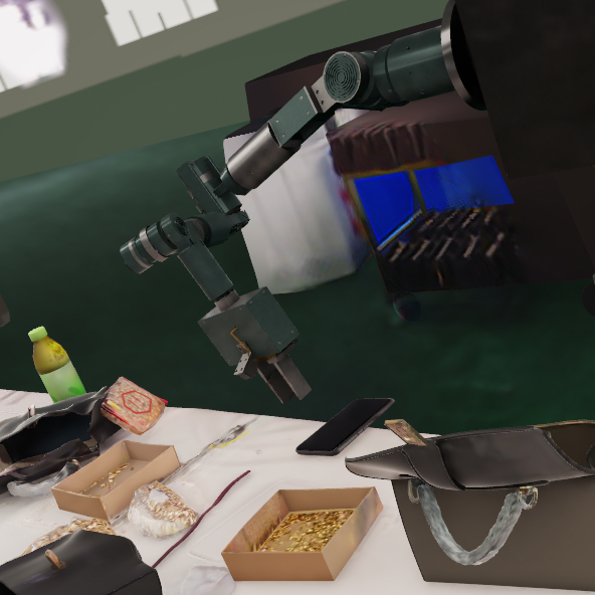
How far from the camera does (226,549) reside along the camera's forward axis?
120.3 centimetres

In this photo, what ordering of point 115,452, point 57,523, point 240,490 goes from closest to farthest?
1. point 240,490
2. point 57,523
3. point 115,452

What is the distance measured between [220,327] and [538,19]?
0.597 meters

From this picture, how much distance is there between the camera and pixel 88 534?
1308mm

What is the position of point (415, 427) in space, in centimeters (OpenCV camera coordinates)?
(38.0, 41.9, 319.3)

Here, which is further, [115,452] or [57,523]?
[115,452]

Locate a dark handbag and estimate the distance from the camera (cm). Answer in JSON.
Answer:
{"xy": [449, 499], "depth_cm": 98.4}

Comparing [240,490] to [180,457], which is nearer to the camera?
[240,490]

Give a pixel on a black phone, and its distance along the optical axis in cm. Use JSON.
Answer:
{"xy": [343, 427], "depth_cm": 148.2}

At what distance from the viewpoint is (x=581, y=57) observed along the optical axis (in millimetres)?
1266

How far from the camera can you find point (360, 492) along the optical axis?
4.086ft

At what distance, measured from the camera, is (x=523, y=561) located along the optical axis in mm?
966

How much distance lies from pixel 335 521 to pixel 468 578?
0.854 ft

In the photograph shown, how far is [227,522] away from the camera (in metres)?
1.361

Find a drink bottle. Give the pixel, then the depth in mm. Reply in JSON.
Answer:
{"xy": [54, 373], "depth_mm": 1879}

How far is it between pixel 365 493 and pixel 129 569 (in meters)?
0.300

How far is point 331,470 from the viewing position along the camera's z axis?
139.1 cm

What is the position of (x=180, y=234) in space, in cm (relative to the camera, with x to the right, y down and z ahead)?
(-16.0, -8.5, 140.1)

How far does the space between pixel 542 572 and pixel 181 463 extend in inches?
30.63

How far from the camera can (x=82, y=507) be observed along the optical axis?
1.548m
